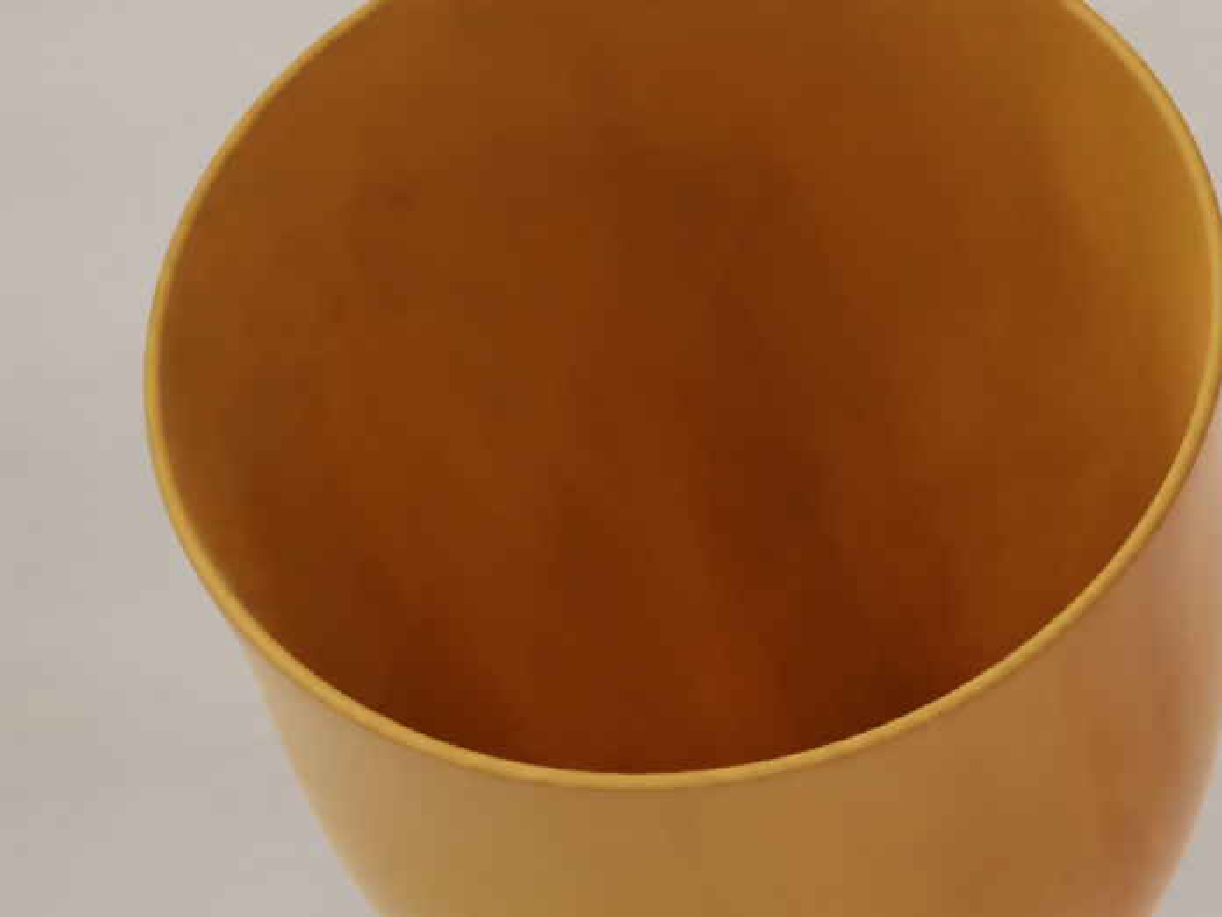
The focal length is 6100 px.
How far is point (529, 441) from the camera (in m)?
0.528
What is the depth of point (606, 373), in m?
0.527
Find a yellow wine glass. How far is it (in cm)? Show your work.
Pixel: (726, 810)
Edge pixels: (326, 840), (1211, 780)
Size in the image = sqrt((1211 - 326)^2 + (840 - 780)^2) = 887 px
True size ≈ 7.0 cm
Distance = focal length * true size / size in the image = 6100 * 7.0 / 887 = 48.1 cm
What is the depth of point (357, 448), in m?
0.510
